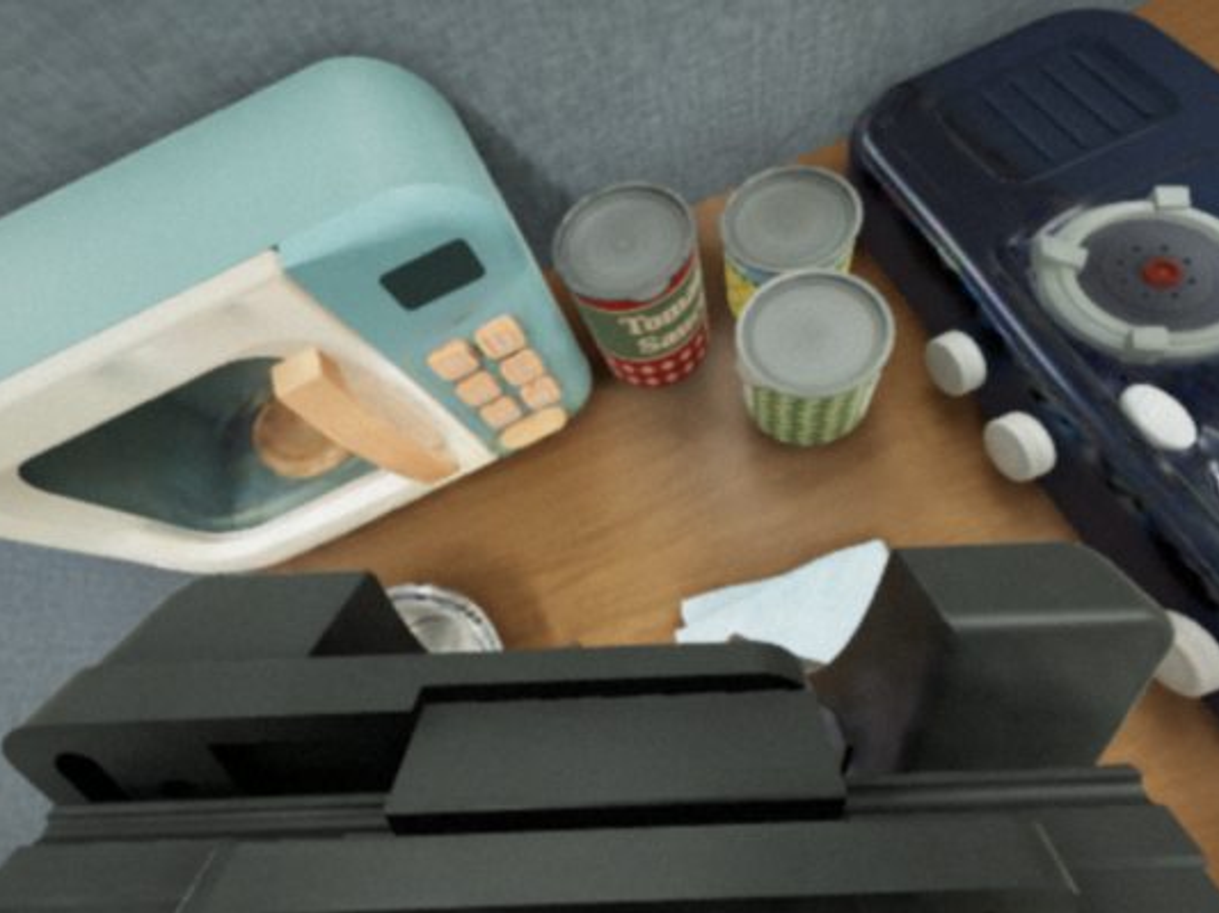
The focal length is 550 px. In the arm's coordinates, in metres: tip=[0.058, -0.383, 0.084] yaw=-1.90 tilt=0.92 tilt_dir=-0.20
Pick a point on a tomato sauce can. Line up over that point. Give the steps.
Tomato sauce can: at (636, 250)
Where the gripper would land: (689, 657)
Gap right in the image ≈ -0.006 m
Gap up in the image ≈ 0.163 m
Image right, in the arm's axes = (cos(yaw), sin(yaw)) = (cos(-1.90), sin(-1.90)) = (-0.323, -0.946)
Image up, in the arm's axes = (-sin(yaw), cos(yaw)) = (0.946, -0.323)
Move = gap right · image right + gap up · image up = -0.006 · (-0.323, -0.946) + 0.163 · (0.946, -0.323) = (0.156, -0.047) m
Target = tip + move = (0.058, -0.383) + (0.156, -0.047) = (0.214, -0.430) m
Distance to move = √(0.156² + (-0.047)²) = 0.163 m
Lined up before the move (within 0.02 m)? 0.163 ≥ 0.02, so no
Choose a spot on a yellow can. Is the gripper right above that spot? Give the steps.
Yellow can: at (794, 236)
Where the gripper would land: (689, 657)
Gap right in the image ≈ 0.064 m
Gap up in the image ≈ 0.179 m
Image right, in the arm's axes = (cos(yaw), sin(yaw)) = (cos(-1.90), sin(-1.90)) = (-0.323, -0.946)
Image up, in the arm's axes = (-sin(yaw), cos(yaw)) = (0.946, -0.323)
Move = gap right · image right + gap up · image up = 0.064 · (-0.323, -0.946) + 0.179 · (0.946, -0.323) = (0.149, -0.118) m
Target = tip + move = (0.058, -0.383) + (0.149, -0.118) = (0.207, -0.501) m
Distance to move = √(0.149² + (-0.118)²) = 0.190 m
Lined up (within 0.02 m)? 0.190 ≥ 0.02, so no
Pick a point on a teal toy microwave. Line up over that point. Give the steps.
Teal toy microwave: at (298, 202)
Where the gripper would land: (689, 657)
Gap right in the image ≈ -0.096 m
Gap up in the image ≈ 0.131 m
Image right, in the arm's axes = (cos(yaw), sin(yaw)) = (cos(-1.90), sin(-1.90)) = (-0.323, -0.946)
Image up, in the arm's axes = (-sin(yaw), cos(yaw)) = (0.946, -0.323)
Move = gap right · image right + gap up · image up = -0.096 · (-0.323, -0.946) + 0.131 · (0.946, -0.323) = (0.155, 0.049) m
Target = tip + move = (0.058, -0.383) + (0.155, 0.049) = (0.213, -0.334) m
Distance to move = √(0.155² + 0.049²) = 0.163 m
Lined up before the move (within 0.02 m)? 0.163 ≥ 0.02, so no
